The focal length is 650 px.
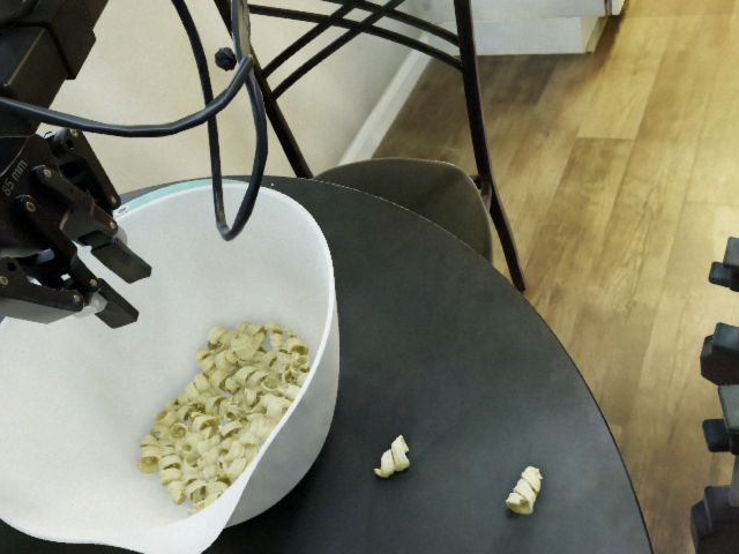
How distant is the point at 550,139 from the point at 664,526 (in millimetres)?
1083

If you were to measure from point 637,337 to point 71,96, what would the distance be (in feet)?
3.91

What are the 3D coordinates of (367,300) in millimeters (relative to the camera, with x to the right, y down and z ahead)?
(-2, 23, 628)

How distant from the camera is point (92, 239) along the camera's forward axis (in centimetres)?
41.8

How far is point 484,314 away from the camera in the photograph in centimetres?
57.5

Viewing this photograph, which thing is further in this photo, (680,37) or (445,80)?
(445,80)

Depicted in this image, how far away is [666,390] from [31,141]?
1219 millimetres

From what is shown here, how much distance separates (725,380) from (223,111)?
1.26 metres

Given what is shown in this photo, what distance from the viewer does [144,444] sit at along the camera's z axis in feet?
1.85

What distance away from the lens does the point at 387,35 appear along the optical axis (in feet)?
3.72

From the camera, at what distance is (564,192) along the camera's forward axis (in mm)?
1686

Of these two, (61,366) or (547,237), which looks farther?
(547,237)

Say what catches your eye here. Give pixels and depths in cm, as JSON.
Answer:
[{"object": "black chair", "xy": [462, 216], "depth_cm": 106.9}]

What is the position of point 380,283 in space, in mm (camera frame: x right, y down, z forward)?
(11, 6, 638)

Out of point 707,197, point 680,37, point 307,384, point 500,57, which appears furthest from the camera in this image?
point 500,57

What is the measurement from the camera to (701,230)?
4.856 ft

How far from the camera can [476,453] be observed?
19.53 inches

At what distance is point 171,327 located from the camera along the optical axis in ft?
1.98
